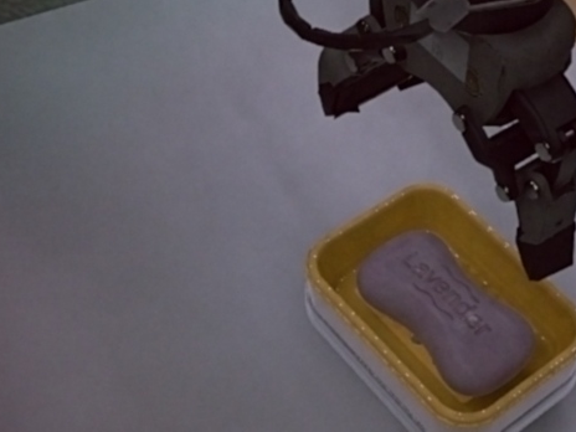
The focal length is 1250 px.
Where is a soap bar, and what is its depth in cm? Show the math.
Position in the image: (438, 296)
Opposite edges: (379, 245), (512, 378)
Span in pixels = sqrt((512 - 379)^2 + (378 - 245)^2) = 188 px
Physical span ≈ 9.5 cm
Distance from the camera = focal length * physical span / span in pixels = 1250 * 9.5 / 188 = 63.2 cm
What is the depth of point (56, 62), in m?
0.755
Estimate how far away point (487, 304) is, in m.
0.600
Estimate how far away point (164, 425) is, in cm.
60.6
